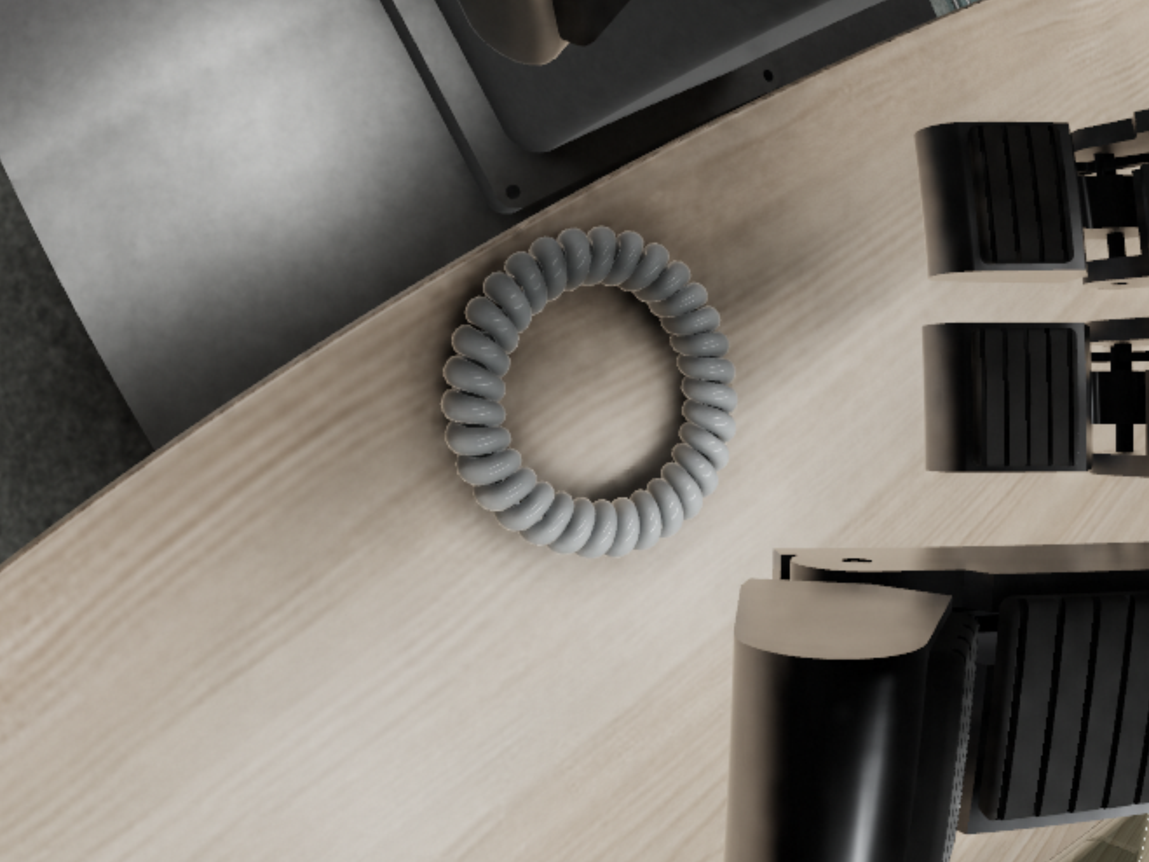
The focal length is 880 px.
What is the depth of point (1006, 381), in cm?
12.0
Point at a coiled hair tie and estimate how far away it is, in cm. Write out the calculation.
Position in the image: (537, 510)
Edge pixels: (589, 232), (589, 557)
Apparent span = 557 - 232 = 325 px
Real span ≈ 5.2 cm
Depth = focal length * real span / apparent span = 880 * 5.2 / 325 = 14.1 cm
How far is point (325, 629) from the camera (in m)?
0.129
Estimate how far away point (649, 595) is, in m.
0.155
